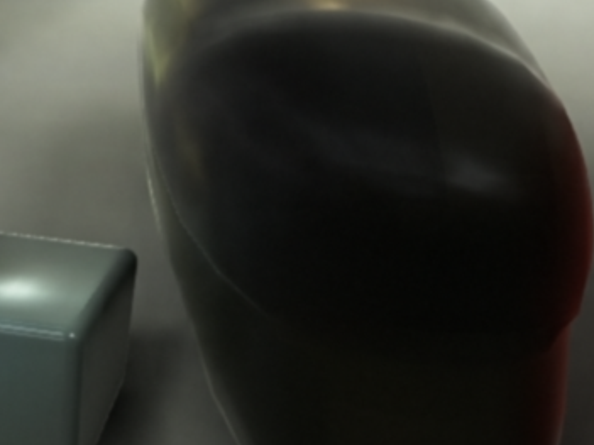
> Depth to point (283,2), please.
about 51.2 cm
> Estimate depth: point (506,280).
about 48.1 cm
> Is it the case that point (474,132) is closer to the camera than point (146,44)?
yes
> the depth at point (430,0)?
about 51.5 cm
> Find the distance between point (222,215) and the camera.
about 50.1 cm
> Depth reading at point (376,307)?
about 48.8 cm
